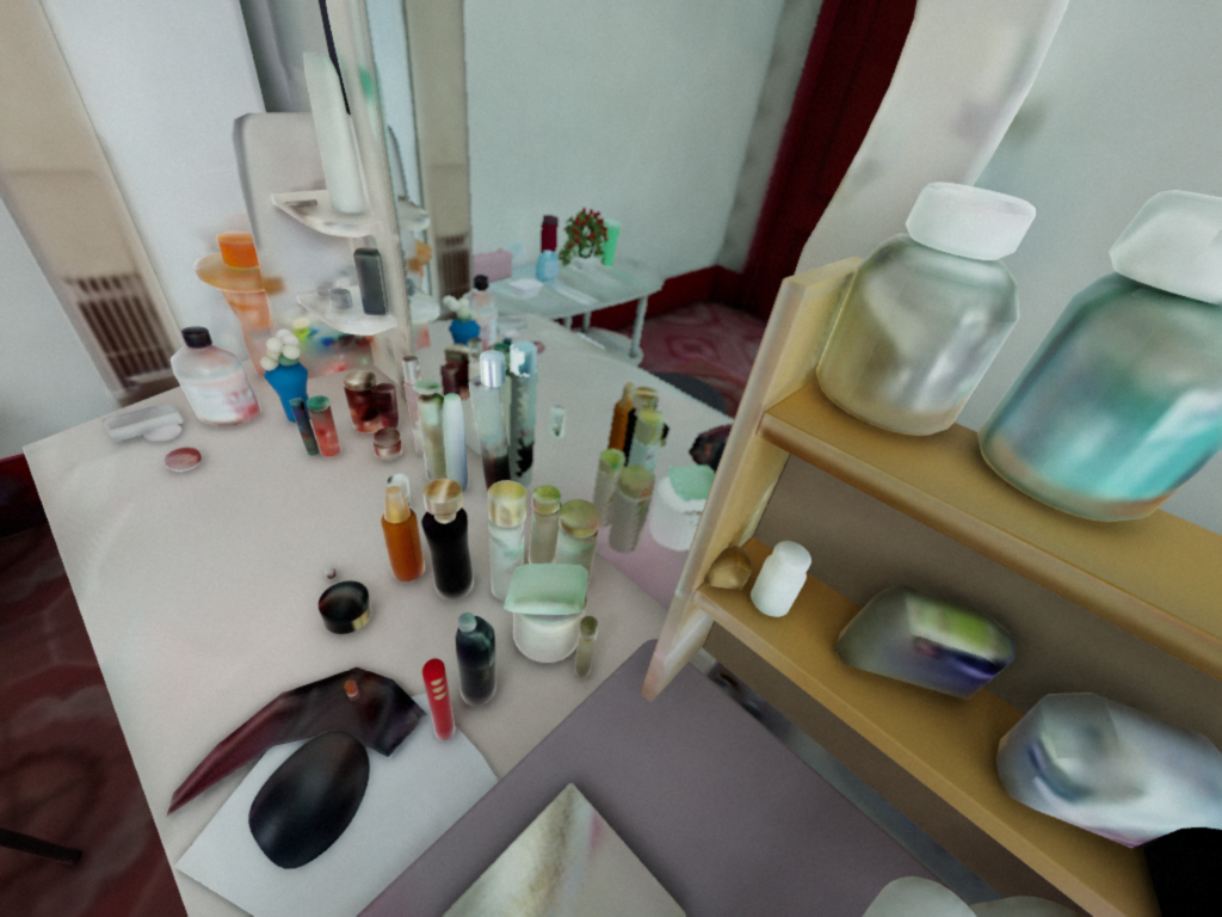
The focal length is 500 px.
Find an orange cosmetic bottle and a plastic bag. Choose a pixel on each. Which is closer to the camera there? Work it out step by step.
Orange cosmetic bottle: at (402, 570), depth ≈ 60.1 cm
Plastic bag: at (1122, 800), depth ≈ 23.8 cm
Compare the depths: 23.8 < 60.1
Answer: plastic bag
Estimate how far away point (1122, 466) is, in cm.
20.6
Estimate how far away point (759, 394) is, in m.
0.267
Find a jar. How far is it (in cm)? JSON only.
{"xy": [957, 319], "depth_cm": 22.7}
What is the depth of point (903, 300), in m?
0.234
